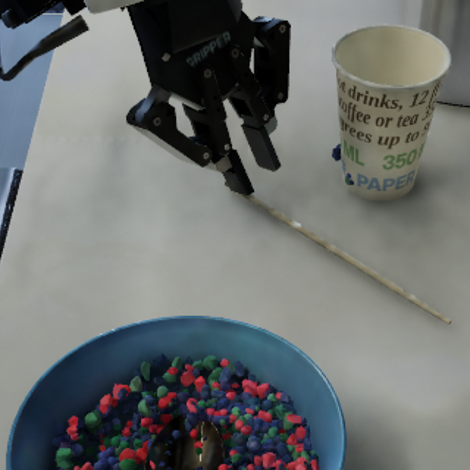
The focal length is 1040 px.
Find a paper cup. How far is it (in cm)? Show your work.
Location: (382, 122)
Endpoints: (391, 25), (391, 199)
Apparent size = 199 - 25 = 174 px
Actual size ~ 13.2 cm
Depth = focal length * actual size / apparent size = 1040 * 13.2 / 174 = 78.9 cm
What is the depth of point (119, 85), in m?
0.908
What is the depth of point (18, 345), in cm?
67.2
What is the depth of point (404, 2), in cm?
103.3
